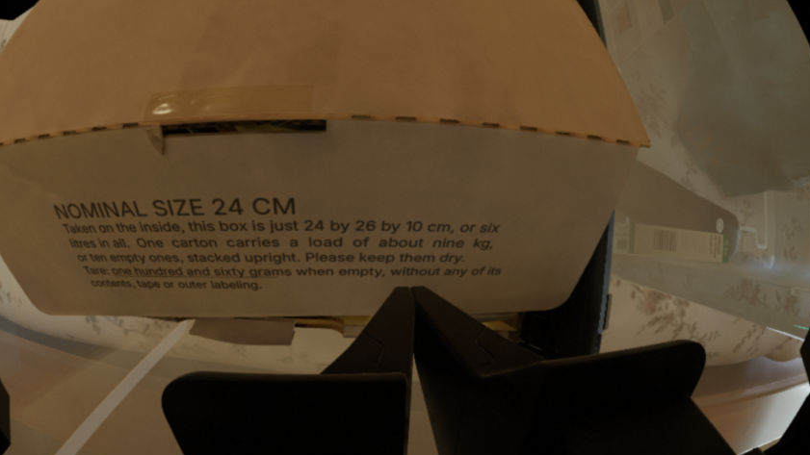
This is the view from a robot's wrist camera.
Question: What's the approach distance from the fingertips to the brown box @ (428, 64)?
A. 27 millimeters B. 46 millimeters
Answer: A

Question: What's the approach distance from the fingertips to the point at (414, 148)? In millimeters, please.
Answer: 16 millimeters.

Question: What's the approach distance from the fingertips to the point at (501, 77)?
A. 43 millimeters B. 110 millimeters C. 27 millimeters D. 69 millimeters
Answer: C

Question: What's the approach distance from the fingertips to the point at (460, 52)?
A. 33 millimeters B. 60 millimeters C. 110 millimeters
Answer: A

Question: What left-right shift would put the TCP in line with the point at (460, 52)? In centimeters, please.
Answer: Right by 1.9 centimeters.

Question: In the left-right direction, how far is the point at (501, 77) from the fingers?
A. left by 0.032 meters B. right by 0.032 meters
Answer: B

